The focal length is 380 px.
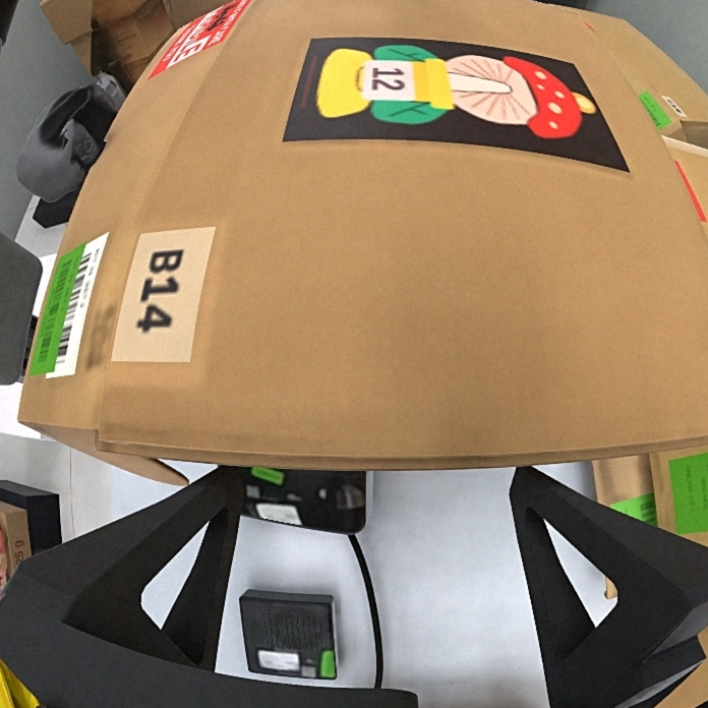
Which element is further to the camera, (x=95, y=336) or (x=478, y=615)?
(x=478, y=615)

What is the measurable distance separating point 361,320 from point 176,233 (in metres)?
0.062

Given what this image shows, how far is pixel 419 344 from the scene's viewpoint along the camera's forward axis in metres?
0.088

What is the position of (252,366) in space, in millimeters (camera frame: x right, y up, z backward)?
(-24, -3, -88)

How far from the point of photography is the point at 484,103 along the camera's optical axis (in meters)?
0.113

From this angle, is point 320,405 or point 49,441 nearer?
point 320,405

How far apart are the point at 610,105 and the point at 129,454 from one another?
22.1 centimetres

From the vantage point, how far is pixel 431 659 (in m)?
0.226

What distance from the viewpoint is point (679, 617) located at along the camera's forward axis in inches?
1.30

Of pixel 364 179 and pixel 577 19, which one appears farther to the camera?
pixel 577 19

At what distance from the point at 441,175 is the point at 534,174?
3.1cm

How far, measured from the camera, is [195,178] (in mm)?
106

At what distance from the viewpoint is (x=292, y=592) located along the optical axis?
248 mm

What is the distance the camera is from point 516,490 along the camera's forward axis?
10.7 cm

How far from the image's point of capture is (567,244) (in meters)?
0.094

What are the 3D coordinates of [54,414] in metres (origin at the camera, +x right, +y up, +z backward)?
(-0.098, -0.018, -0.096)

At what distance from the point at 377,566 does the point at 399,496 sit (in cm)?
5.7
